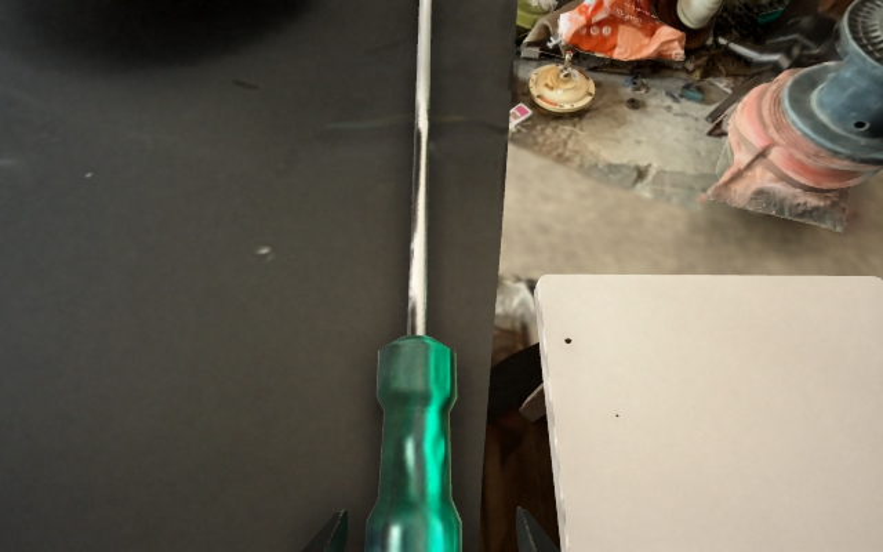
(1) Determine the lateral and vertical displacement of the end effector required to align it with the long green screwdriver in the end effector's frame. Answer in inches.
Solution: 0.0 left / 1.0 up
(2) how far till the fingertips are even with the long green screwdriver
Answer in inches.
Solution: 0.3
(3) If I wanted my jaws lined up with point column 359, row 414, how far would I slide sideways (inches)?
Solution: 0.7 left
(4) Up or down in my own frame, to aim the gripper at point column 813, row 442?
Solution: down
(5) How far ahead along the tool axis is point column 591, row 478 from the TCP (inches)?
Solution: 6.7
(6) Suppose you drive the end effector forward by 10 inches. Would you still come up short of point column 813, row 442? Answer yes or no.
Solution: No.
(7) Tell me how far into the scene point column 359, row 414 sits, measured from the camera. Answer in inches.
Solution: 4.0
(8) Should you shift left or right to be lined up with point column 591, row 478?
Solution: right
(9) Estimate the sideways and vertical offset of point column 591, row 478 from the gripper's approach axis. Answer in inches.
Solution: 3.9 right / 4.4 down
